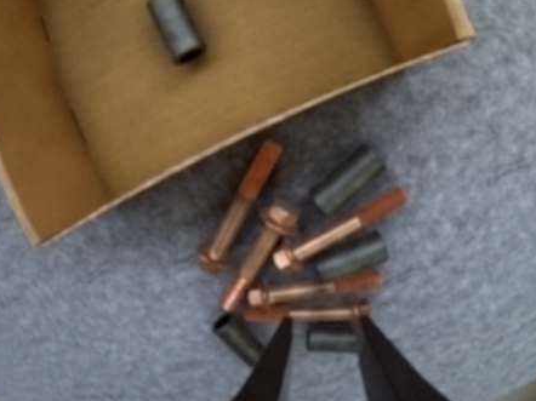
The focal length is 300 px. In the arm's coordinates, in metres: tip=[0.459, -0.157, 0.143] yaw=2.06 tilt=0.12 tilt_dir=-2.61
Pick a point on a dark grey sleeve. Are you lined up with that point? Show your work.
Dark grey sleeve: at (325, 261)
Spot straight below the gripper: (317, 267)
Error right in the picture ≈ 0.003 m
Error up in the picture ≈ 0.013 m
Picture right, in the arm's axes = (cos(yaw), sin(yaw)) = (cos(2.06), sin(2.06)) = (-0.470, 0.883)
Picture up, in the arm's axes = (-sin(yaw), cos(yaw)) = (-0.883, -0.470)
Move = error right × picture right + error up × picture up = 0.003 × (-0.470, 0.883) + 0.013 × (-0.883, -0.470) = (-0.013, -0.003) m
Goal = tip + move = (0.459, -0.157) + (-0.013, -0.003) = (0.446, -0.160) m
Length of the move = √((-0.013)² + (-0.003)²) = 0.013 m
Lined up (within 0.02 m)? 0.013 < 0.02, so yes
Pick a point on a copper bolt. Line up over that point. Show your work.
Copper bolt: at (285, 211)
Spot straight below the gripper: (317, 267)
Error right in the picture ≈ -0.017 m
Error up in the picture ≈ 0.040 m
Picture right, in the arm's axes = (cos(yaw), sin(yaw)) = (cos(2.06), sin(2.06)) = (-0.470, 0.883)
Picture up, in the arm's axes = (-sin(yaw), cos(yaw)) = (-0.883, -0.470)
Move = error right × picture right + error up × picture up = -0.017 × (-0.470, 0.883) + 0.040 × (-0.883, -0.470) = (-0.027, -0.034) m
Goal = tip + move = (0.459, -0.157) + (-0.027, -0.034) = (0.432, -0.191) m
Length of the move = √((-0.027)² + (-0.034)²) = 0.043 m
Lined up already (within 0.02 m)? 0.043 ≥ 0.02, so no
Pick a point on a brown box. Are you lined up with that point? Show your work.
Brown box: at (100, 118)
Spot straight below the gripper: (317, 267)
Error right in the picture ≈ -0.120 m
Error up in the picture ≈ 0.089 m
Picture right, in the arm's axes = (cos(yaw), sin(yaw)) = (cos(2.06), sin(2.06)) = (-0.470, 0.883)
Picture up, in the arm's axes = (-sin(yaw), cos(yaw)) = (-0.883, -0.470)
Move = error right × picture right + error up × picture up = -0.120 × (-0.470, 0.883) + 0.089 × (-0.883, -0.470) = (-0.022, -0.148) m
Goal = tip + move = (0.459, -0.157) + (-0.022, -0.148) = (0.437, -0.305) m
Length of the move = √((-0.022)² + (-0.148)²) = 0.150 m
Lined up (within 0.02 m)? 0.150 ≥ 0.02, so no
